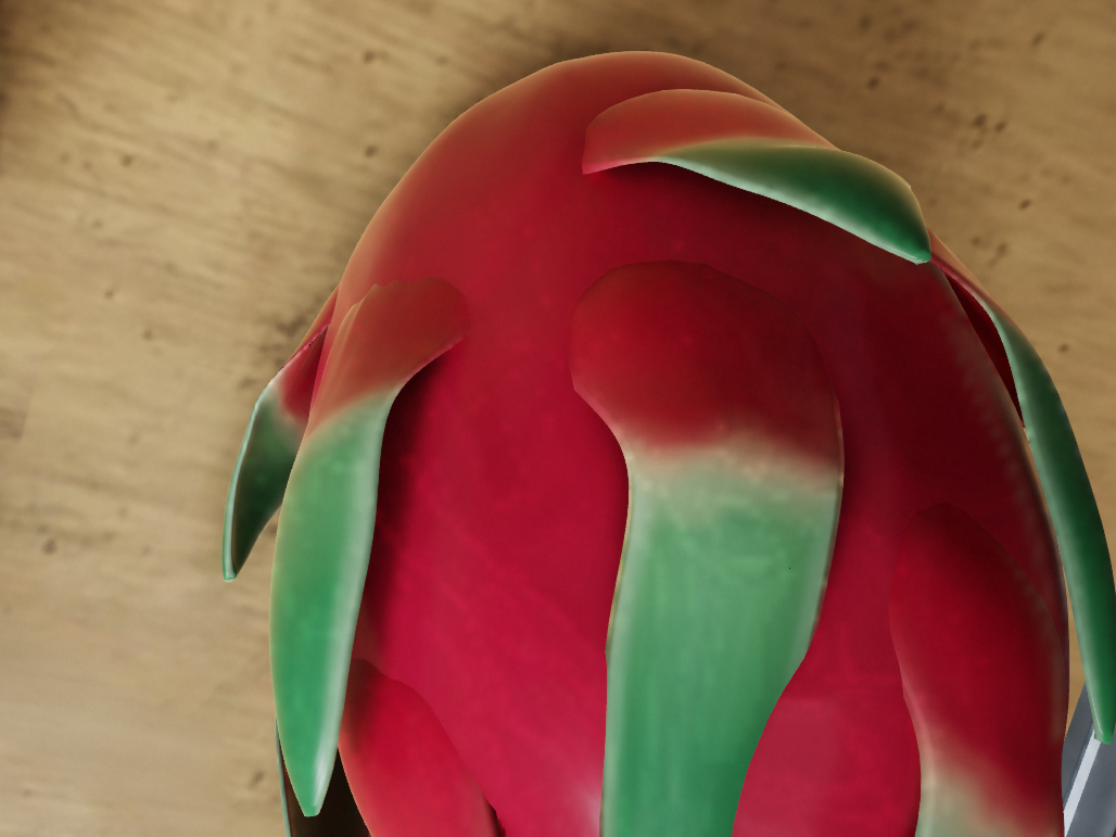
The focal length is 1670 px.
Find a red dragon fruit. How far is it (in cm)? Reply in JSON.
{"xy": [537, 487], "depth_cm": 17.0}
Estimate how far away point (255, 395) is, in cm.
24.7
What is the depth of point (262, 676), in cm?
25.6
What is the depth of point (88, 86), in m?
0.23
